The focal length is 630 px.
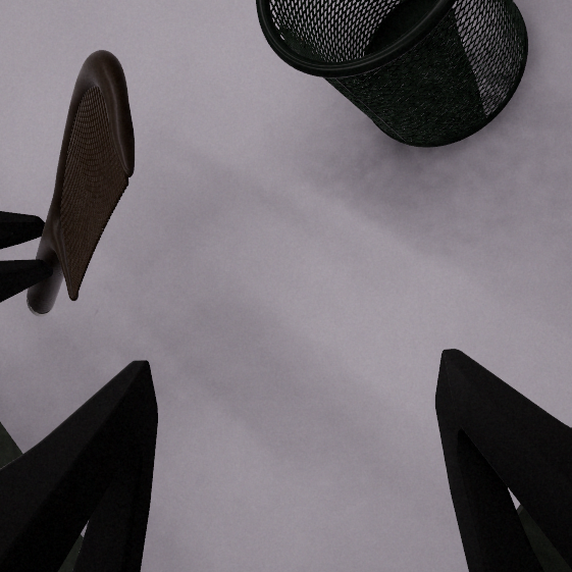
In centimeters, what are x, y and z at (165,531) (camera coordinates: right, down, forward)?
(-6.9, 14.2, 36.4)

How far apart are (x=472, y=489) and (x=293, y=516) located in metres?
0.236

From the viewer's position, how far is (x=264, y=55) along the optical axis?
1.214 ft

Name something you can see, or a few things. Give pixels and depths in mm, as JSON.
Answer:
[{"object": "brown comb", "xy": [92, 109], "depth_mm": 184}, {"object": "black mesh cup", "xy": [422, 30], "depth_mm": 209}]

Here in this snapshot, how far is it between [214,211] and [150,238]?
0.053 m

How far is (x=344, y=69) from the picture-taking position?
0.223 meters

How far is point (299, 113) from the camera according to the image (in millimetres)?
351

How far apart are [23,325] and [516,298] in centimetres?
34.8

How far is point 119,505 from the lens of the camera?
10.2 cm

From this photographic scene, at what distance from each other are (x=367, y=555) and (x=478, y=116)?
8.42 inches

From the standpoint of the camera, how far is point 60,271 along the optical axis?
0.934 feet

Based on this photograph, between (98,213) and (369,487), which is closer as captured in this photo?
(98,213)

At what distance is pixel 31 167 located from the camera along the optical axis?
18.94 inches

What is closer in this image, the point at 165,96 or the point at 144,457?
the point at 144,457

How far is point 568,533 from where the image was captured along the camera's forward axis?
6.9cm

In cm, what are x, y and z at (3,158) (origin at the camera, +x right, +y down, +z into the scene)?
(-22.5, -10.2, 50.2)

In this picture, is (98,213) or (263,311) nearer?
(98,213)

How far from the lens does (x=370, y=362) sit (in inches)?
12.17
